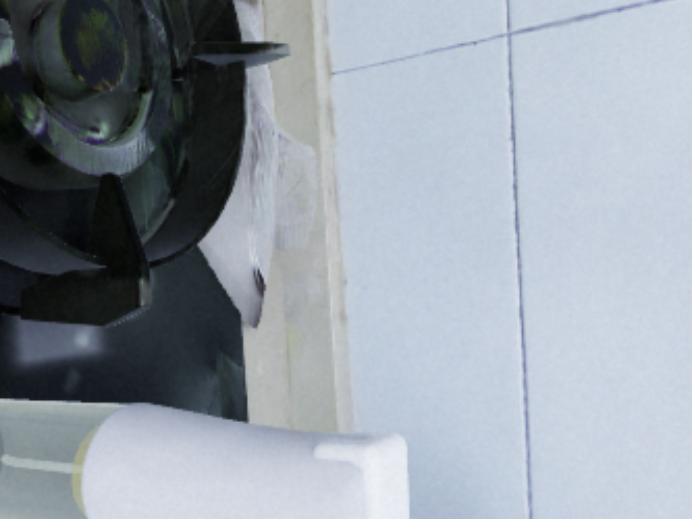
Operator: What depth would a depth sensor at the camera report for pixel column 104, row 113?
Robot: About 36.3 centimetres.
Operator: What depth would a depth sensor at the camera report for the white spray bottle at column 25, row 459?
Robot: About 25.6 centimetres.
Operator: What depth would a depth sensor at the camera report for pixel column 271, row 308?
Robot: About 54.6 centimetres.
